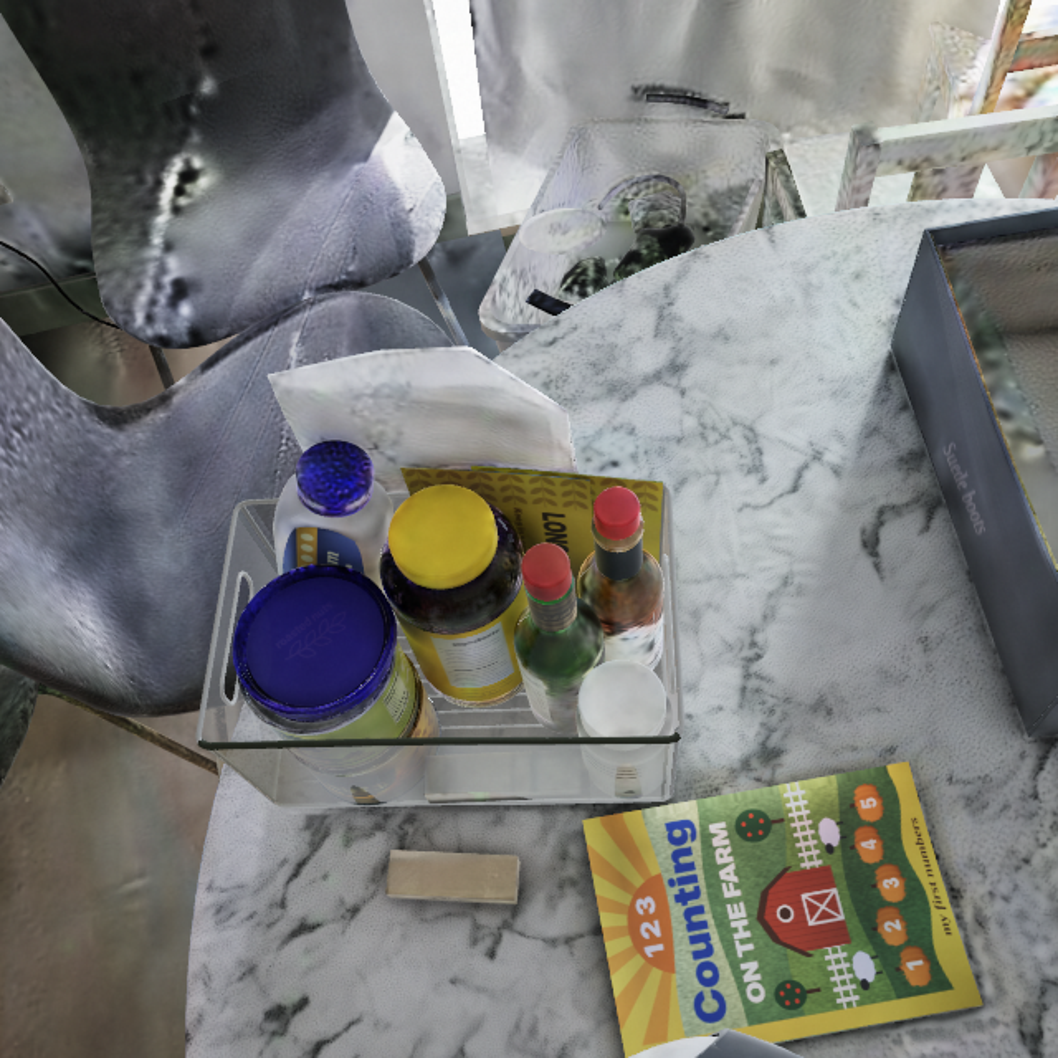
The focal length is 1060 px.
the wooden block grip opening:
2.6 centimetres.
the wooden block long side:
7.6 centimetres.
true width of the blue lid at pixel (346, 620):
8.6 centimetres.
